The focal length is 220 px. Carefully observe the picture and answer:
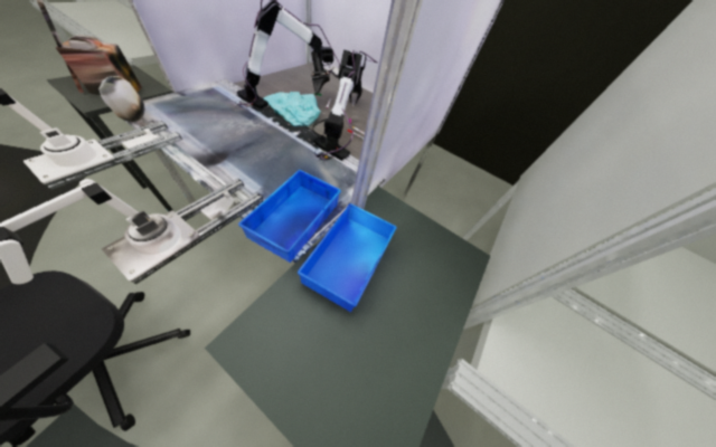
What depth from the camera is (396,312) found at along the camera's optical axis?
715mm

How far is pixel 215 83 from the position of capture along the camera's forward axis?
1.356m

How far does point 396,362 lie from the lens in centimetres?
63.1

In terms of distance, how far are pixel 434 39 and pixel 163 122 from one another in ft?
3.926

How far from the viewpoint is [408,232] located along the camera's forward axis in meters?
0.914

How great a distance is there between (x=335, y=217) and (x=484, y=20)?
1099mm

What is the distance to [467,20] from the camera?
0.808 meters

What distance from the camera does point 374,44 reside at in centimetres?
147.1

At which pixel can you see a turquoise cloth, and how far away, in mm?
(291, 103), 1290 mm

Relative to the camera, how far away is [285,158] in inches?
41.76

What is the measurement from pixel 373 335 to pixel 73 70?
5.764 ft

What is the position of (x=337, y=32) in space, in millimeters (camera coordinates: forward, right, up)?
(1571, -146, 1349)

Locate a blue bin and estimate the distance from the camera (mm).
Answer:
(297, 219), 861 mm

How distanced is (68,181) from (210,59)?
96.3 centimetres

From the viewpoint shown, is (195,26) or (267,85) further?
(267,85)

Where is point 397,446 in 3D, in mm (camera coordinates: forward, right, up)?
(528, 94, -531)

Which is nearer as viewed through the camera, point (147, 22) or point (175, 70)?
point (147, 22)

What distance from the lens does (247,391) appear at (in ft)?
1.781

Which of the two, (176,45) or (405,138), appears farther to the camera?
(176,45)
